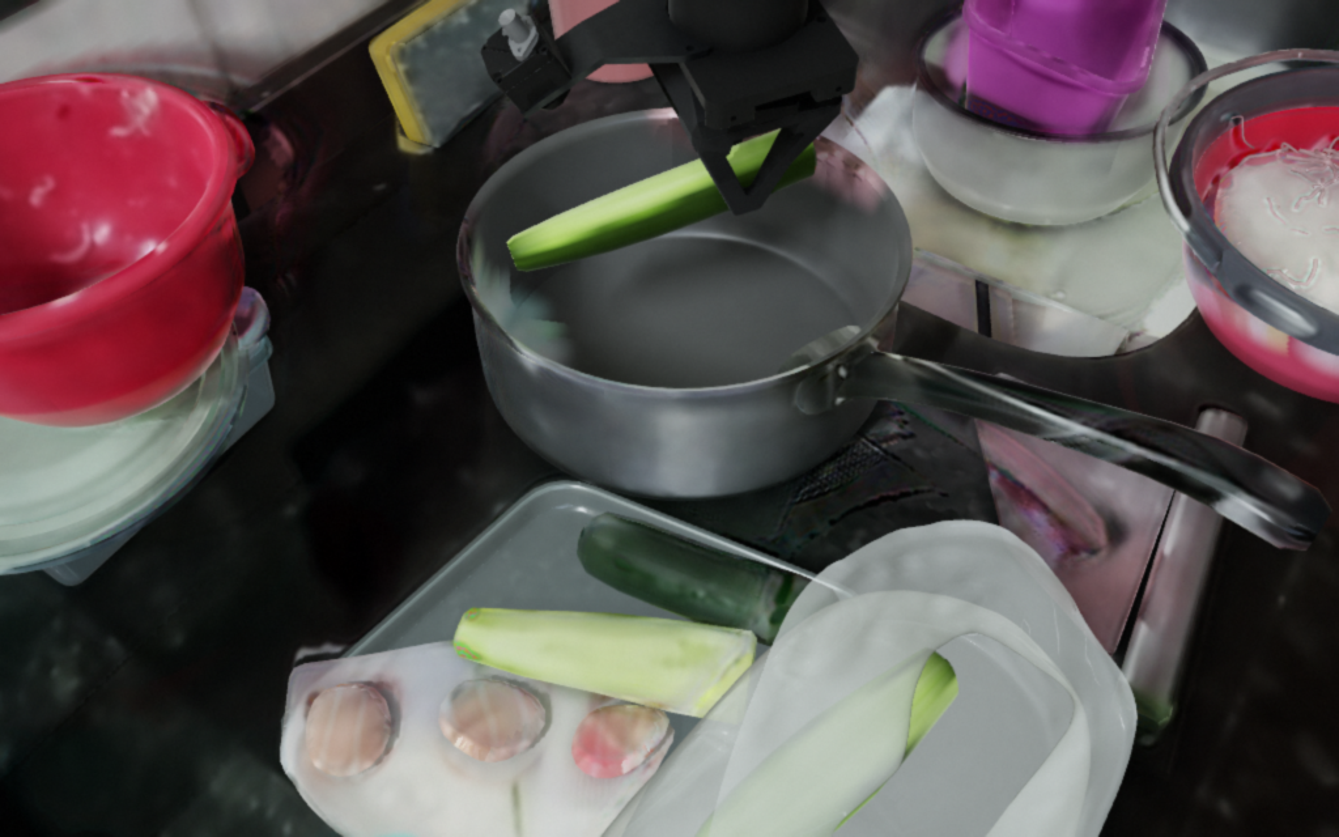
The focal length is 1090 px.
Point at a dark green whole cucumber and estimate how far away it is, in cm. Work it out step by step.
Pixel: (615, 543)
Edge pixels: (675, 614), (700, 542)
Span in the image = sqrt((700 - 675)^2 + (614 - 542)^2) = 76 px
Physical span: about 3.3 cm
Depth = focal length * physical span / span in the image = 1090 * 3.3 / 76 = 47.3 cm
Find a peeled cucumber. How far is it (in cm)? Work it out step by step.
Pixel: (598, 665)
Edge pixels: (597, 692), (610, 612)
Span in the image = sqrt((610 - 597)^2 + (692 - 612)^2) = 81 px
Physical span: about 3.4 cm
Depth = focal length * physical span / span in the image = 1090 * 3.4 / 81 = 45.8 cm
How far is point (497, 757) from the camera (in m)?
0.432
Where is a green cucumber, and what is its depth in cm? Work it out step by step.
Pixel: (646, 205)
Edge pixels: (606, 194), (625, 247)
Span in the image = sqrt((625 - 606)^2 + (247 - 194)^2) = 56 px
Physical span: about 2.6 cm
Depth = focal length * physical span / span in the image = 1090 * 2.6 / 56 = 50.6 cm
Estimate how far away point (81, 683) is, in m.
0.477
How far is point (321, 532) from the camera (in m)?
0.526
